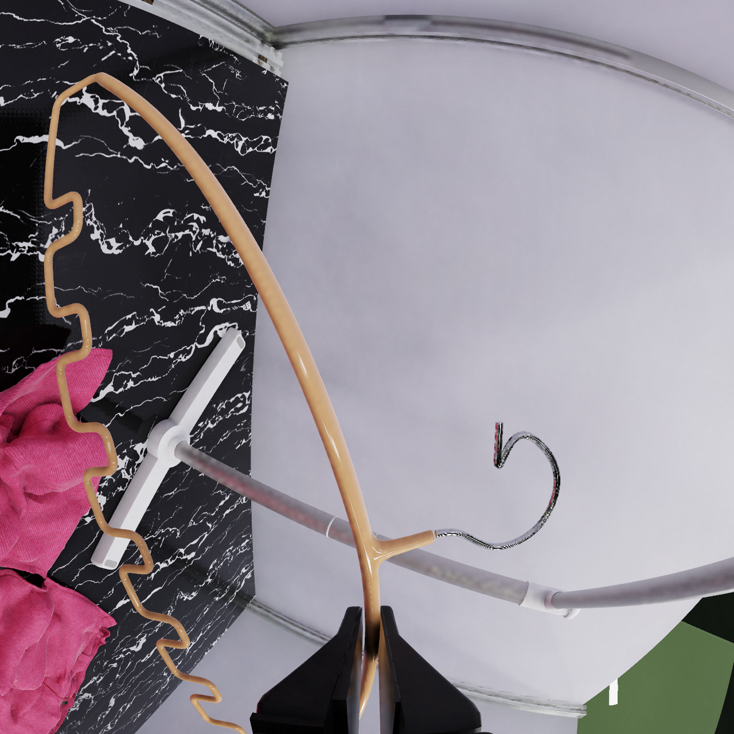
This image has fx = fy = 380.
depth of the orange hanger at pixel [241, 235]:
0.106 m
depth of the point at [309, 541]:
0.700 m
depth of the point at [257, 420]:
0.651 m
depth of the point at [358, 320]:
0.527 m
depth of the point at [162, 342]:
0.407 m
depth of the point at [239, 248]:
0.106 m
